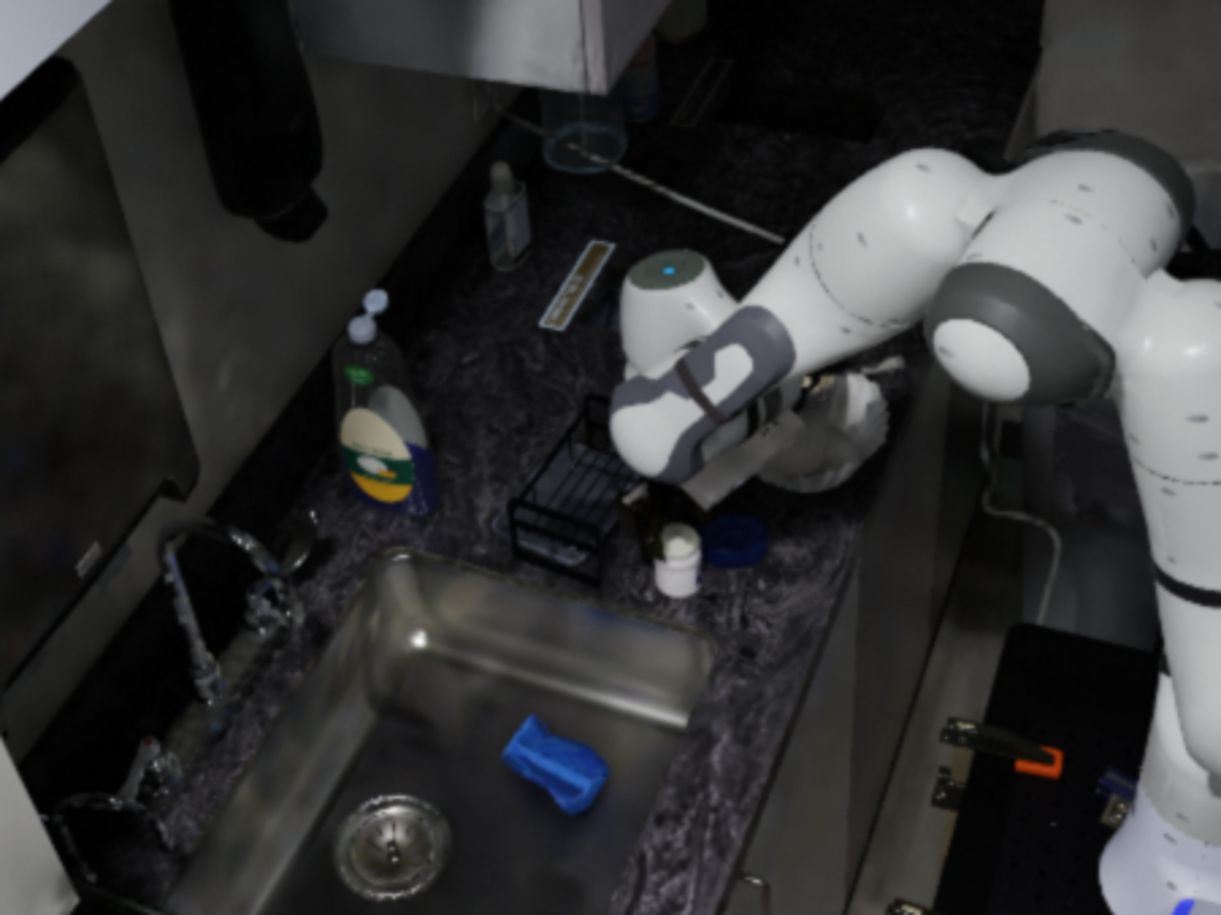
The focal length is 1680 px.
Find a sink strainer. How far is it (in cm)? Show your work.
Location: (391, 845)
Edges: (365, 875), (420, 820)
Span in the image = √((420 - 365)² + (875 - 820)²) = 78 px
Physical span ≈ 8.1 cm
Distance = focal length × physical span / span in the image = 1680 × 8.1 / 78 = 174.5 cm
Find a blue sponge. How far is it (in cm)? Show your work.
Location: (548, 751)
Edges: (517, 731), (598, 795)
Span in the image = √((598 - 517)² + (795 - 731)²) = 103 px
Physical span ≈ 11.3 cm
Distance = focal length × physical span / span in the image = 1680 × 11.3 / 103 = 184.3 cm
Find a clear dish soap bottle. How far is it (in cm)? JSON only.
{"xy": [383, 420], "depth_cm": 178.4}
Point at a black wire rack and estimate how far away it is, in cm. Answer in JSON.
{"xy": [575, 480], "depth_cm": 188.6}
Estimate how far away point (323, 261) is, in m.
1.928
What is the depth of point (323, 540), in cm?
187.7
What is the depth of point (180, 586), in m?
1.591
